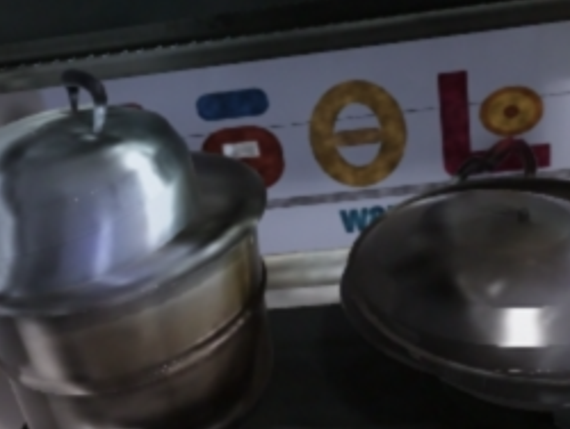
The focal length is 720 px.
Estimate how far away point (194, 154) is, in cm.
85.9
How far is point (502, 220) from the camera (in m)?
0.693
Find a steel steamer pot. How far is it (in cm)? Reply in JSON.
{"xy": [110, 402], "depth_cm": 65.7}
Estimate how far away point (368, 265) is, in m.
0.714
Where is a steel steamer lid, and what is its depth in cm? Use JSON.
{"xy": [33, 211], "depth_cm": 60.6}
